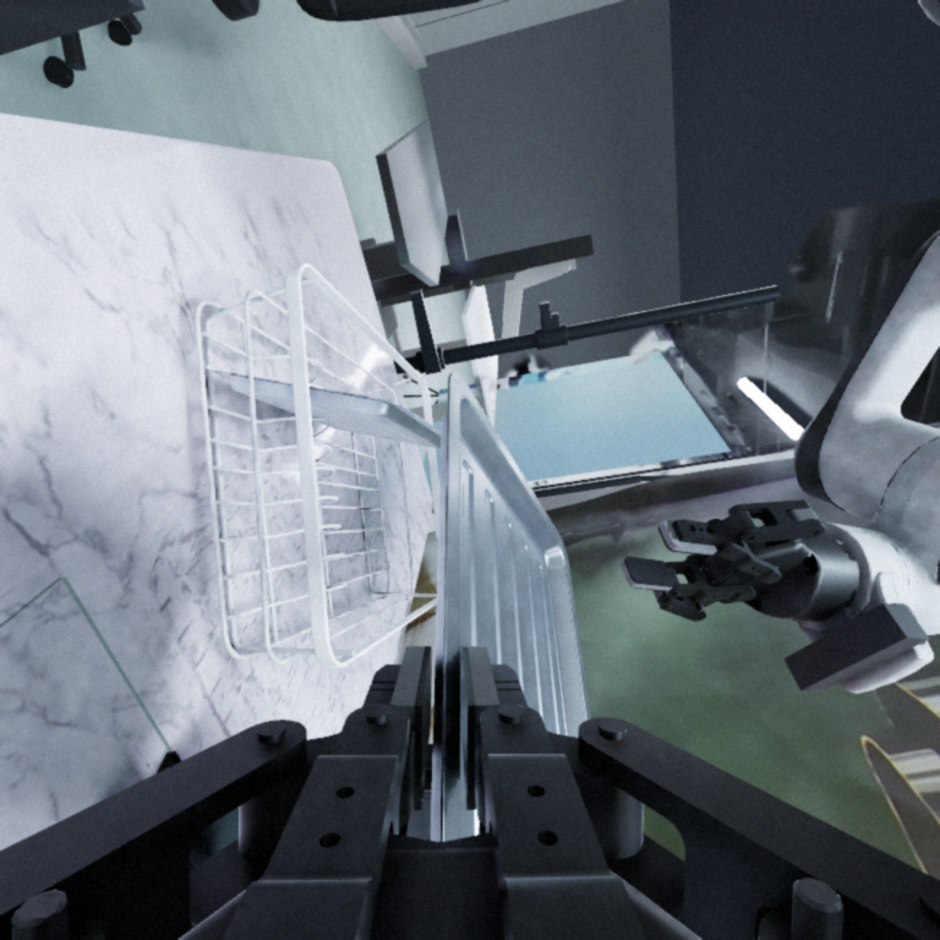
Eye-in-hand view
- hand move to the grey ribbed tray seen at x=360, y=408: Left 7 cm; up 9 cm; forward 26 cm.
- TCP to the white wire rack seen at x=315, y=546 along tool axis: 23 cm.
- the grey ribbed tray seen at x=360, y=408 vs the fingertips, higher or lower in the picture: Higher.
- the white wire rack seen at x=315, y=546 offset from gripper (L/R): Left 9 cm.
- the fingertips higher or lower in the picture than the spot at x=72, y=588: Lower.
